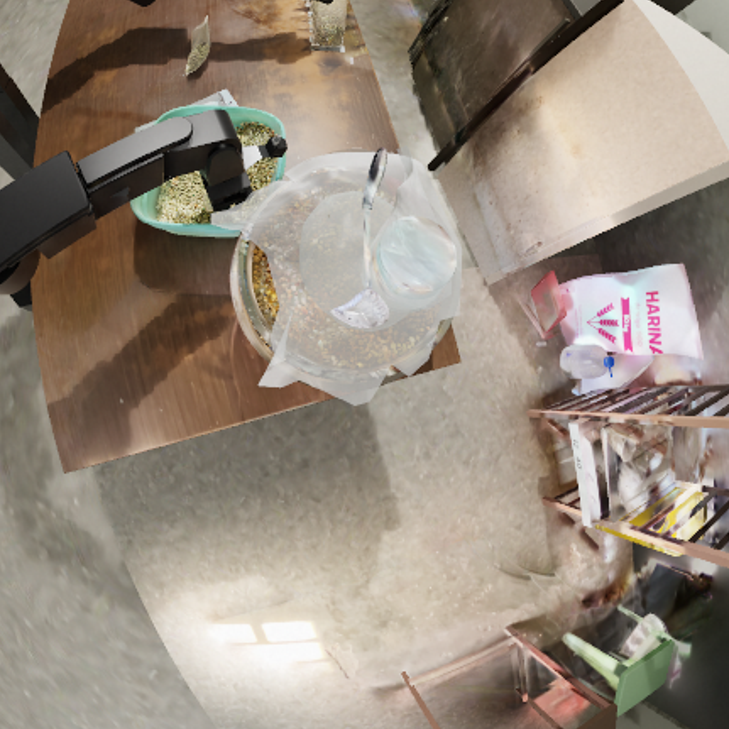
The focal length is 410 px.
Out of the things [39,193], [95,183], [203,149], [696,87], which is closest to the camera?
[39,193]

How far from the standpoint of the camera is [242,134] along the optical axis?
2.167 ft

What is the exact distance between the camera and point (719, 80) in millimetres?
575

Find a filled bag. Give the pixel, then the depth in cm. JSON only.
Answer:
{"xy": [332, 22], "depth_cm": 71.3}

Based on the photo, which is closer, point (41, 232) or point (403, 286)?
point (41, 232)

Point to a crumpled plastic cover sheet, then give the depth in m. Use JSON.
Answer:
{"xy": [315, 254], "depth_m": 0.486}

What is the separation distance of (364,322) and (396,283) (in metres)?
0.062

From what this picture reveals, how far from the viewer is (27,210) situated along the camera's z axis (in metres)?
0.308

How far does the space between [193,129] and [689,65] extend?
1.025 m

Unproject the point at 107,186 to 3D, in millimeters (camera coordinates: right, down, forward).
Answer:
(-301, -204, 377)

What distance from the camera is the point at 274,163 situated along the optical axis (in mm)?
669

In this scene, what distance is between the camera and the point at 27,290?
1.039 meters

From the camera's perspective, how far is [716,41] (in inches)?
30.71

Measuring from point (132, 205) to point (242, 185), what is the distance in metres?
0.201

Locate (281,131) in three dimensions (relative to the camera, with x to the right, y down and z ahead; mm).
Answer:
(-153, -409, 628)

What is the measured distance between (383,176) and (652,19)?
2.724 feet

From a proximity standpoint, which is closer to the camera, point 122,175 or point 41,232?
point 41,232

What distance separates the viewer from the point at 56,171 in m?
0.319

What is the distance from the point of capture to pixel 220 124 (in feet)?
1.455
